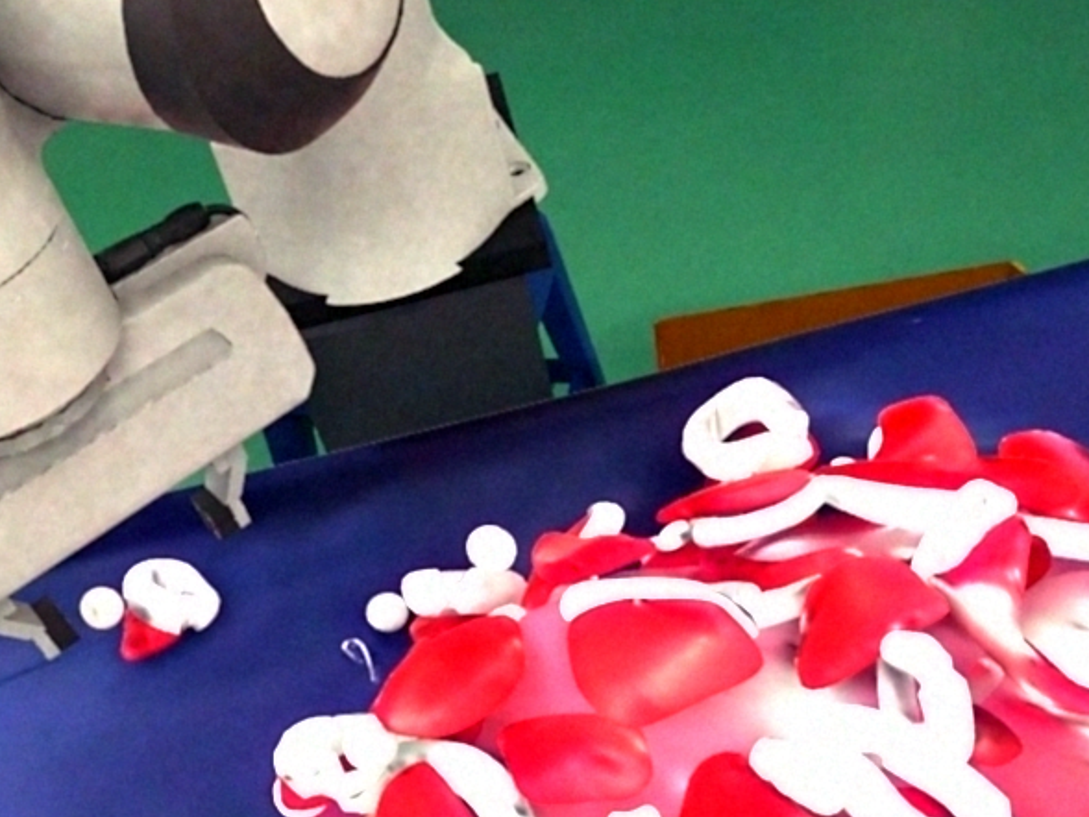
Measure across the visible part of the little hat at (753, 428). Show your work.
Real size ≈ 5.4 cm
Endpoints: (684, 441), (807, 419)
Size in pixels = √((807 - 684)² + (441 - 419)²) = 125 px
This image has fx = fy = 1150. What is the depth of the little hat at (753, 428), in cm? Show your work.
Depth = focal length · real size / size in pixels = 1150 · 5.4 / 125 = 49.7 cm
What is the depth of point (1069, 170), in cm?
173.2
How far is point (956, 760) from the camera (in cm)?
32.4
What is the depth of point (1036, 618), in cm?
38.5
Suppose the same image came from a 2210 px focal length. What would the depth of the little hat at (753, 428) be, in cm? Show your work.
Depth = focal length · real size / size in pixels = 2210 · 5.4 / 125 = 95.5 cm
